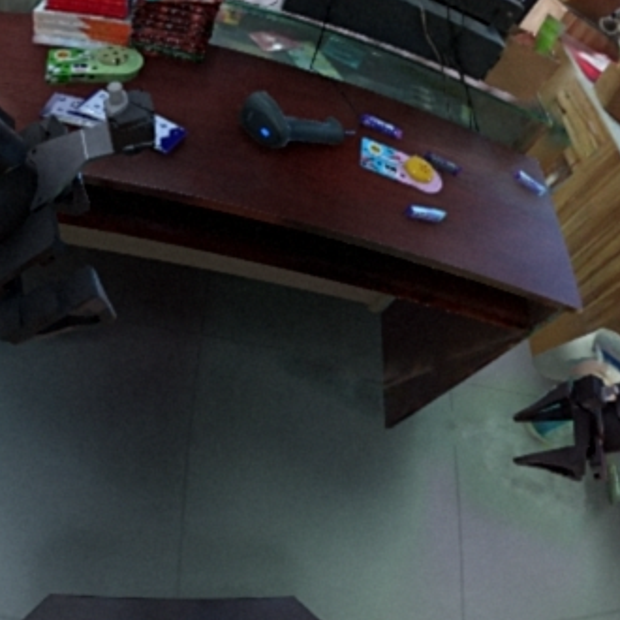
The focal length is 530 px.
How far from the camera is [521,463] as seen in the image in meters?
0.524

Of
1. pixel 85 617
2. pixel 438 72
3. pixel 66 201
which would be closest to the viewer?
pixel 66 201

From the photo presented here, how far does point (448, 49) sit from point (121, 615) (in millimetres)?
1219

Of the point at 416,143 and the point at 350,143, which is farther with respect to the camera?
the point at 416,143

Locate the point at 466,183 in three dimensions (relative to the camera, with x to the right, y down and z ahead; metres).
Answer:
(0.290, -0.242, 0.946)

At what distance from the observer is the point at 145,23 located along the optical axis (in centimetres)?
76.6

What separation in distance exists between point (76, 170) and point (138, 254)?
4.198ft

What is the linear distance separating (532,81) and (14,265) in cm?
103.5

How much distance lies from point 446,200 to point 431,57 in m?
0.294

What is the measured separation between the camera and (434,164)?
0.920 m

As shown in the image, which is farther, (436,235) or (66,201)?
(436,235)

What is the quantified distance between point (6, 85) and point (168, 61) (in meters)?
0.278

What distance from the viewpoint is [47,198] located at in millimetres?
262

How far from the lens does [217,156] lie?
754 millimetres

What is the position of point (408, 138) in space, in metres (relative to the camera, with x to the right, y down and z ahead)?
(0.182, -0.325, 0.950)

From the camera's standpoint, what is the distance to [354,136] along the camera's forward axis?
0.892m

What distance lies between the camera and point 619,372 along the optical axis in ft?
4.743

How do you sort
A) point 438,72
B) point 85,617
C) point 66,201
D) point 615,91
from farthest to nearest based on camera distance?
point 615,91 > point 438,72 > point 85,617 > point 66,201

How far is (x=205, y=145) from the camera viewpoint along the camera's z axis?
2.488ft

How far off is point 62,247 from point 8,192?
0.043 metres

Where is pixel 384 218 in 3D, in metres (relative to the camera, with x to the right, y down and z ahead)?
(0.114, -0.142, 0.810)

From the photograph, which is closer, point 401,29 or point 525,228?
point 401,29

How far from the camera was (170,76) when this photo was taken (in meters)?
0.817
